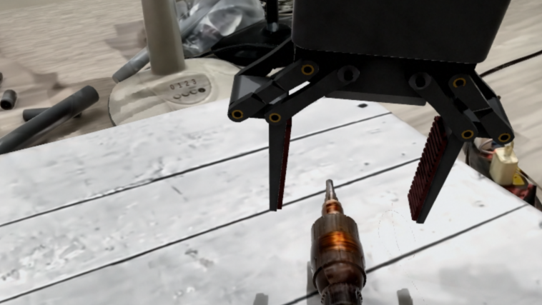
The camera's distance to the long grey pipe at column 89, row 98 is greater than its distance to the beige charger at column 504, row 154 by 11.5 in.
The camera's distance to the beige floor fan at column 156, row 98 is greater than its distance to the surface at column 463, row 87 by 34.5 in.
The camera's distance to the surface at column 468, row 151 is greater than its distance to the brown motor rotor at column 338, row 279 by 23.2 in.
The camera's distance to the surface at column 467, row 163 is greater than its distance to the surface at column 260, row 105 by 24.6 in.
